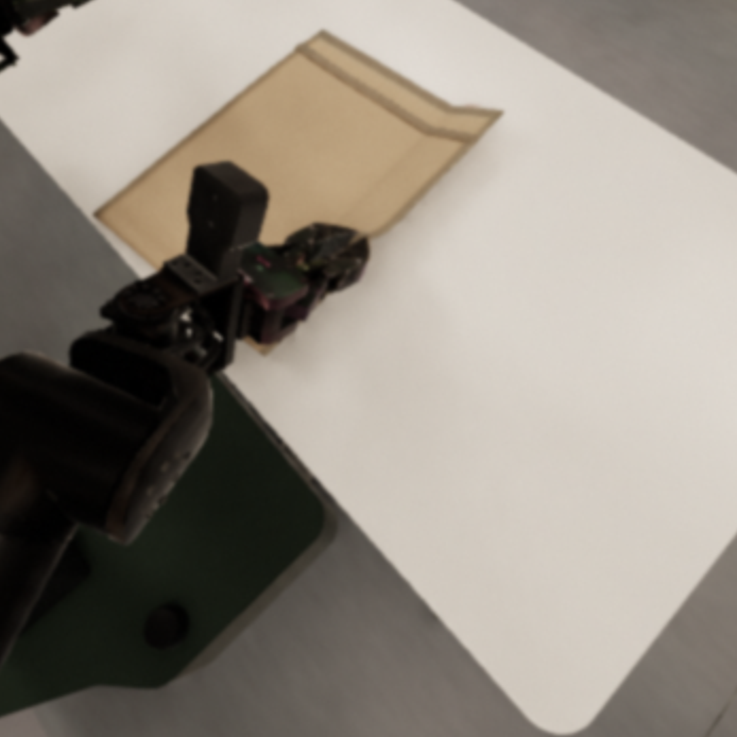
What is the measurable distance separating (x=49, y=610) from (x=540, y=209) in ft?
3.360

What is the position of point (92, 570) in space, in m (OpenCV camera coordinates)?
(-0.483, 0.346, 1.026)

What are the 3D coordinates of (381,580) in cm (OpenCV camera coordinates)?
(2.8, 45.8, 128.2)

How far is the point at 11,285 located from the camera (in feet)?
5.286

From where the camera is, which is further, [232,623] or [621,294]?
[232,623]

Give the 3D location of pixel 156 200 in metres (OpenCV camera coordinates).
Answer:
(-0.269, -0.214, 0.695)

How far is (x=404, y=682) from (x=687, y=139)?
1.635 meters

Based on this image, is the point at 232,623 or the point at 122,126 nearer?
the point at 122,126

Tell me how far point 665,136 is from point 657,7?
5.225 ft

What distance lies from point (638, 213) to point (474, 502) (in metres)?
0.386

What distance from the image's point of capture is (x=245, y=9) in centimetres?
80.4

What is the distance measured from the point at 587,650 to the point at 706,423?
243 mm

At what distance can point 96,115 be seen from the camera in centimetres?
75.6

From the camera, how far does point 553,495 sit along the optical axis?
0.551 meters

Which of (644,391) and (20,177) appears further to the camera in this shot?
(20,177)

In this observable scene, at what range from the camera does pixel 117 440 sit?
0.320 meters

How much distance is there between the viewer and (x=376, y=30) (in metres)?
0.769

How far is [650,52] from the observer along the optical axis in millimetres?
1732

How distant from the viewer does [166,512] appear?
1047 mm

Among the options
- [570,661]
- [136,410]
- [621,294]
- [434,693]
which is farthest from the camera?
[434,693]

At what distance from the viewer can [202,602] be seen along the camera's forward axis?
3.263ft

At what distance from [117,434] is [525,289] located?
1.488 feet

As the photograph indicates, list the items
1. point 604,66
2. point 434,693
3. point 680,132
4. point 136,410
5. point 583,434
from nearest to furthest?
point 136,410 → point 583,434 → point 434,693 → point 680,132 → point 604,66
